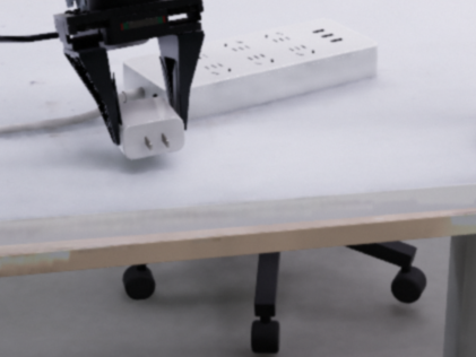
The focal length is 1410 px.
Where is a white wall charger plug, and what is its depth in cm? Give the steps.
Location: (145, 131)
Edge pixels: (119, 132), (183, 121)
Size in pixels = √((183 − 119)² + (132 − 121)²) = 65 px
Physical size ≈ 4.8 cm
Depth = focal length × physical size ÷ size in pixels = 1410 × 4.8 ÷ 65 = 104.1 cm
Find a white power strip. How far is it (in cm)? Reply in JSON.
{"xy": [250, 77], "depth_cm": 116.3}
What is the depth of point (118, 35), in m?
1.014
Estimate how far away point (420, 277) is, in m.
2.134
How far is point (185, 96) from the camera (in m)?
1.051
